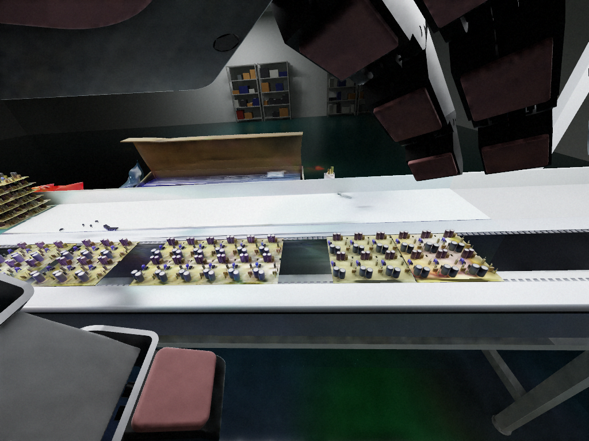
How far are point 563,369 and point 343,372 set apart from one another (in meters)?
0.722

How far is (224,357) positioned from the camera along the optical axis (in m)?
1.078

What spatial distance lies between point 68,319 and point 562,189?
4.263 feet

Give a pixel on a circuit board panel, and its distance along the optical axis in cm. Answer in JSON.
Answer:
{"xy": [245, 257], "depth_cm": 45.7}

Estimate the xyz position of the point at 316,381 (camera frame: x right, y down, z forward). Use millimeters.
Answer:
(101, 739, 967)

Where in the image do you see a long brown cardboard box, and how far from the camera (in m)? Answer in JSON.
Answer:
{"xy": [165, 163], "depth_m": 0.829}

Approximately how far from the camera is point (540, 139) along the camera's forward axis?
99mm

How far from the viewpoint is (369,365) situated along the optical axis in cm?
100.7

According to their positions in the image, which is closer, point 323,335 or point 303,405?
point 323,335

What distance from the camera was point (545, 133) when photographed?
0.321 ft

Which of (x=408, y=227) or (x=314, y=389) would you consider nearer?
(x=408, y=227)

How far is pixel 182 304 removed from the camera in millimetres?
381

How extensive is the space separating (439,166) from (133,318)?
506 mm

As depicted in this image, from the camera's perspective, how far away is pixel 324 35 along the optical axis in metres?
0.066

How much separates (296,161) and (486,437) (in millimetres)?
1254

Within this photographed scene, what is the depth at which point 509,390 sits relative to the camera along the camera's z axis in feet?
2.481

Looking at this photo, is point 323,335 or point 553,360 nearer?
point 323,335

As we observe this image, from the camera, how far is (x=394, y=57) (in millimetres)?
87

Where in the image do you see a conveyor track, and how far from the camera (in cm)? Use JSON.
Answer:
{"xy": [305, 312], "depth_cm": 35.4}

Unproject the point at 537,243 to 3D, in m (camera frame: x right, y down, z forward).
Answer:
(0.588, 0.056, 0.511)
